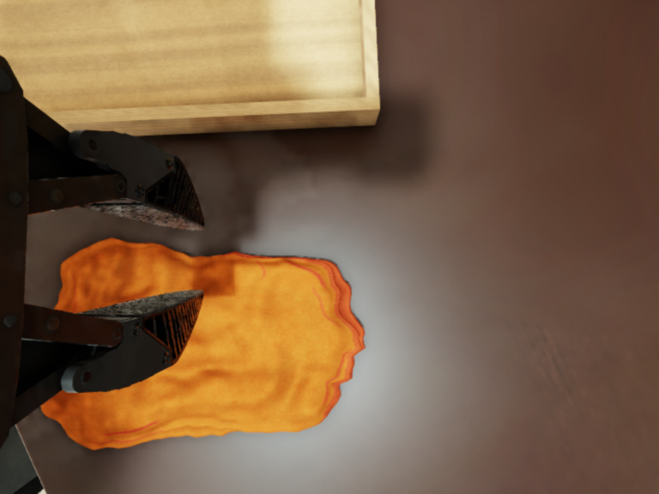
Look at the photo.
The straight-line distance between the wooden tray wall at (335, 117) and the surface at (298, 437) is 0.215m.
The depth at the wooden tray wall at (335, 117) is 0.216m.
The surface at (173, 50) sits 0.227m from the camera.
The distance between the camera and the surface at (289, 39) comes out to 0.227m.
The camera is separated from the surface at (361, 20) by 0.216m.
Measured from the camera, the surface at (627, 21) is 0.234m away.
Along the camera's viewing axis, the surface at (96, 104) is 0.226m out.
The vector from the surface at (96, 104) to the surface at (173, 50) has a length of 0.064m.
